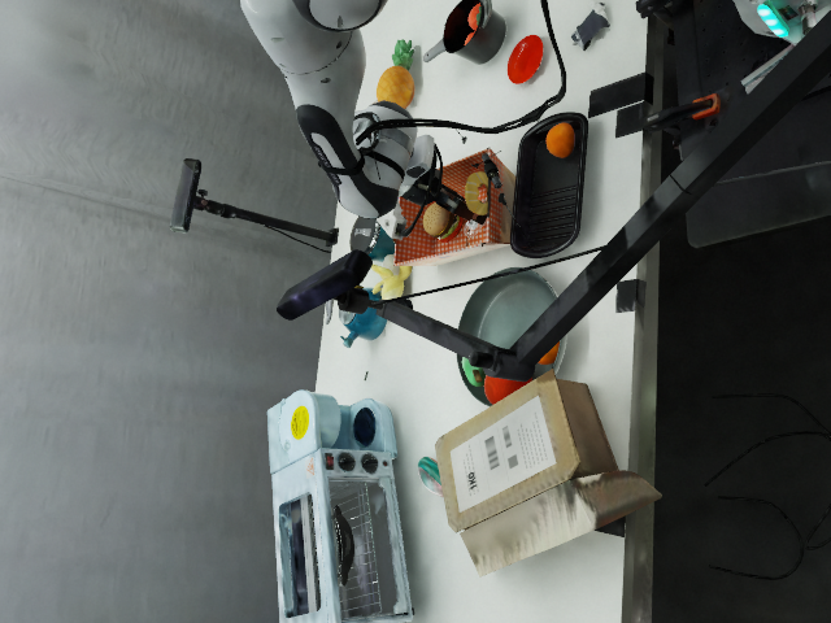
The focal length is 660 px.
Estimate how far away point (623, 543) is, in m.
0.948
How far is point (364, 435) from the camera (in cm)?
141.0
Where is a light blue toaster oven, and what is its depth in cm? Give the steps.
Position in the image: (318, 495)
Edges: (274, 511), (397, 503)
Span in the image = √((397 − 274)² + (511 − 503)²) = 123 px
Real span ≈ 24.6 cm
Distance from the camera = focal length × real span / span in the image = 660 × 24.6 / 123 = 132.0 cm
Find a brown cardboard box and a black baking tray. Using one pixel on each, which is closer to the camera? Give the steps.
Brown cardboard box: pixel (523, 453), depth ≈ 96.5 cm
Black baking tray: pixel (557, 223), depth ≈ 114.5 cm
Comparison: 96.5 < 114.5
Answer: brown cardboard box
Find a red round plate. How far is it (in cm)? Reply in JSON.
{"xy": [530, 62], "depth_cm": 126.6}
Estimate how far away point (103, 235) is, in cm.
183.4
